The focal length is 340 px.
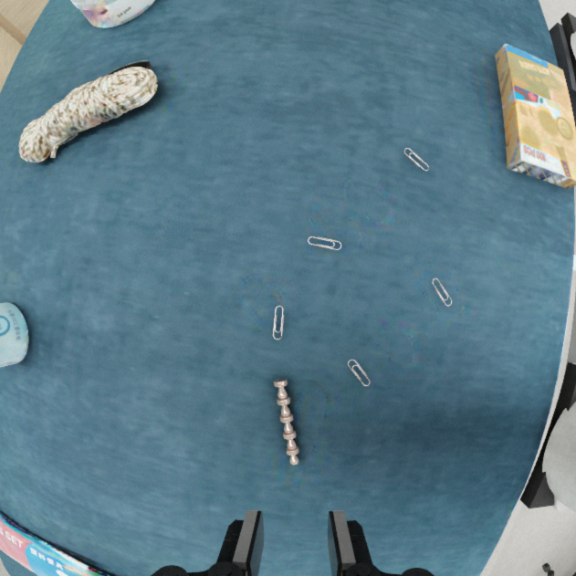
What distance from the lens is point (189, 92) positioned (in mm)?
280

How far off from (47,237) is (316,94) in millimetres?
301

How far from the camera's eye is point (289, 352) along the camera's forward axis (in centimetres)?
27.6

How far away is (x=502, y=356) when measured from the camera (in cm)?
26.9

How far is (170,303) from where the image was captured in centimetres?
28.0

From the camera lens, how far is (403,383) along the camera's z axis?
272mm

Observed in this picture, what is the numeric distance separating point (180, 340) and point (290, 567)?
27.2cm

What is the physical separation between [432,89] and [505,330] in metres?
0.247

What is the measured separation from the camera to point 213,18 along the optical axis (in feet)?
0.920

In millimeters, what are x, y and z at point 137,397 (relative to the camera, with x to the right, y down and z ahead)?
(-141, 101, 281)

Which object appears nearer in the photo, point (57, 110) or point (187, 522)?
point (57, 110)

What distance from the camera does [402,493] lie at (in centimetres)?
27.2

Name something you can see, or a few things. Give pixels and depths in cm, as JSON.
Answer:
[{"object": "clear round tub", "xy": [122, 8], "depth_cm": 26.0}, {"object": "beaded rod", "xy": [290, 450], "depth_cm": 26.5}, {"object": "yellow box", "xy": [528, 101], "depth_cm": 24.2}]

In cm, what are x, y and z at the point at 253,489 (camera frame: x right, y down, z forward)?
(-3.4, 19.0, 27.7)

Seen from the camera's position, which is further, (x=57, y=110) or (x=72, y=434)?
(x=72, y=434)

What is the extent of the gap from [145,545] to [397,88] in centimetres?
55.6

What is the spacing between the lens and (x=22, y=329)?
273 mm
